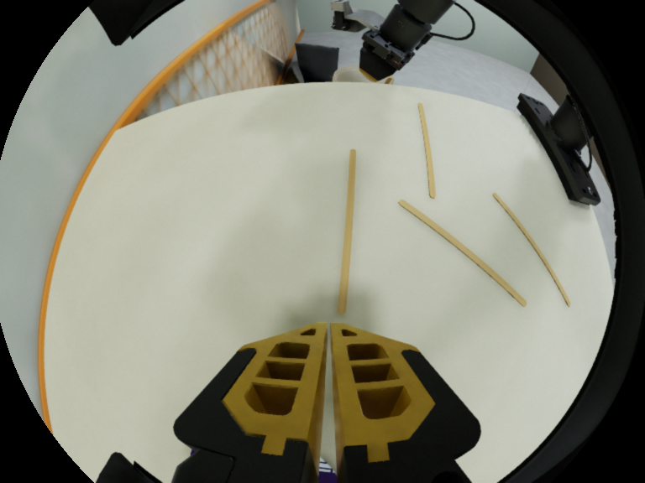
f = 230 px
Given the spot at pixel <290, 303> and the spot at pixel <393, 126>, return the one closer to the camera.
Answer:
The spot at pixel <290, 303>.
Given the spot at pixel <167, 230> and the wooden stick seen at <341, 297>, return the one closer to the camera.
Answer:
The wooden stick seen at <341, 297>.
Given the spot at pixel <530, 345> and the spot at pixel <579, 224>, return the one closer to the camera.
Answer:
The spot at pixel <530, 345>.
is the spot at pixel <346, 214> closer than 4 inches to the camera
Yes or no?
Answer:
No.
the depth at the spot at pixel <270, 311>?
Answer:
Approximately 5.7 inches.
Q: distance between the wooden stick seen at <341, 297> and the spot at pixel <167, 230>?
Answer:
Approximately 6.4 inches.
How far are the spot at pixel <290, 303> and the spot at pixel <270, 311> from each other?
Answer:
Approximately 0.6 inches.
